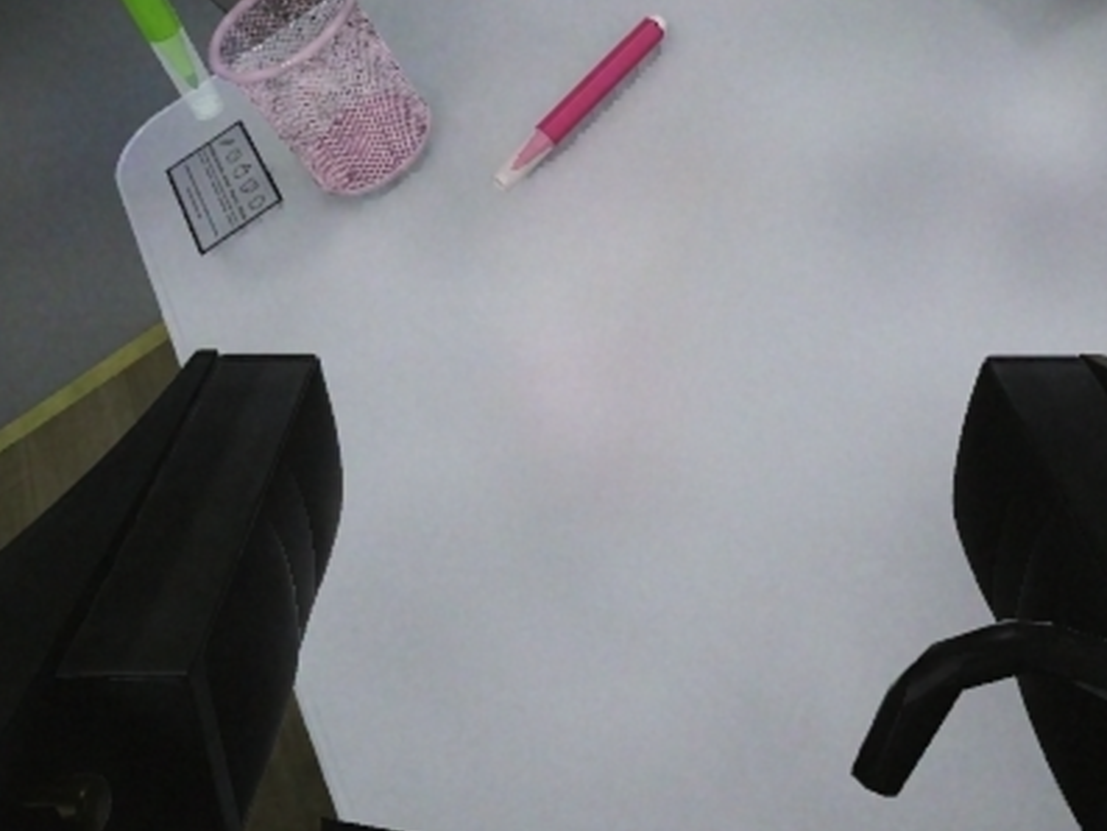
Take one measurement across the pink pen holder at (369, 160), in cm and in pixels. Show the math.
True size ≈ 7.6 cm
Edges: (273, 130), (378, 34)
Size in pixels = √((378 − 273)² + (130 − 34)²) = 142 px
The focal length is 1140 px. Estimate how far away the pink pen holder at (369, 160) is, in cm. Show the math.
Distance from the camera = focal length × true size / size in pixels = 1140 × 7.6 / 142 = 61.0 cm
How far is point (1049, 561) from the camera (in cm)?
8.8
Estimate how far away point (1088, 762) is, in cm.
8.2
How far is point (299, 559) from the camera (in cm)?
9.6
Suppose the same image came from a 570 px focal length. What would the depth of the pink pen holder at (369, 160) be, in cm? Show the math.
Distance from the camera = focal length × true size / size in pixels = 570 × 7.6 / 142 = 30.5 cm
